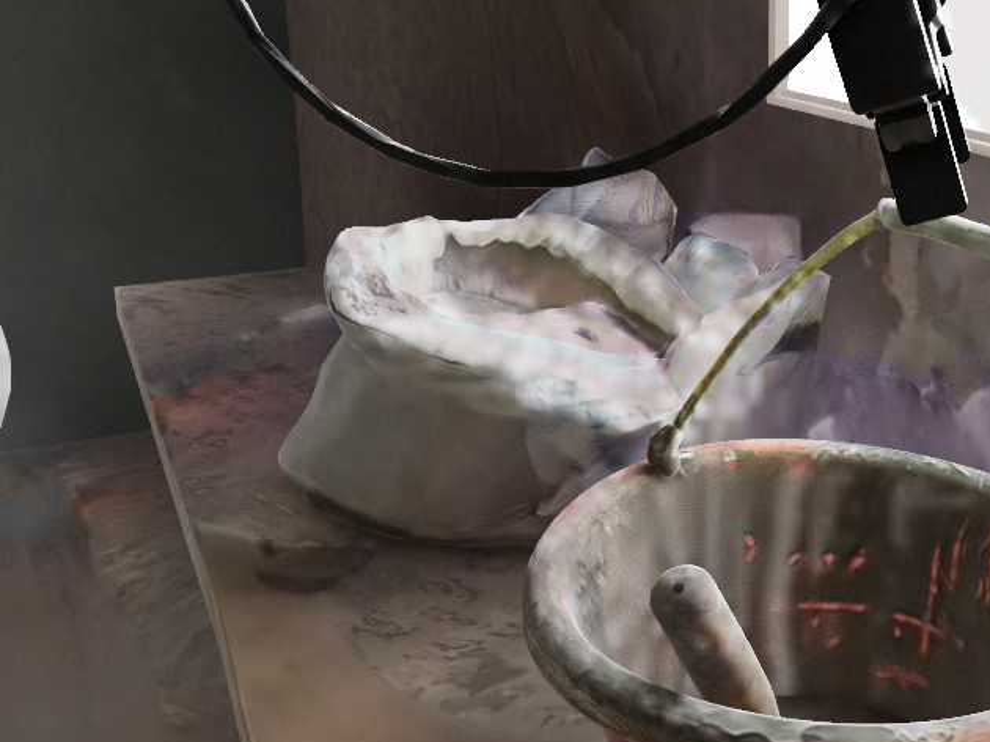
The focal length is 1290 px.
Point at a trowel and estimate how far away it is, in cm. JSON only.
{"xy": [671, 596], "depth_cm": 52.4}
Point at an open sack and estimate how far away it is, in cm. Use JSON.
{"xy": [442, 396], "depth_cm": 93.2}
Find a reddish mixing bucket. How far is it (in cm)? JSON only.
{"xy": [893, 659], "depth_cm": 76.1}
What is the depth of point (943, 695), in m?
0.740
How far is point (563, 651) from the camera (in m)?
0.576
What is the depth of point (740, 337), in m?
0.708
